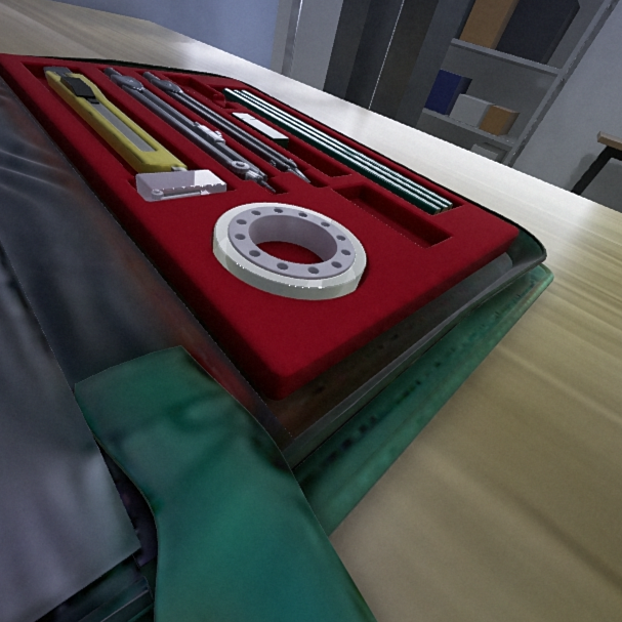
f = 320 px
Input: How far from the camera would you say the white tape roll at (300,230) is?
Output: I'd estimate 10.5 cm.
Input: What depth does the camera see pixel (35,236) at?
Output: Roughly 8.4 cm.
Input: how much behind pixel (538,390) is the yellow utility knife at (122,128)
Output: The gap is 3.3 cm.
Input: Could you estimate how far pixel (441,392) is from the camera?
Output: Around 8.1 cm.
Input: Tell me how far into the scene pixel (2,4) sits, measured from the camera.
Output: Depth: 33.6 cm.
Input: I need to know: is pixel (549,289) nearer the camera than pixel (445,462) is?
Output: no
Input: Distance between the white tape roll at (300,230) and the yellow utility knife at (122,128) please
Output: They're about 9.3 cm apart.
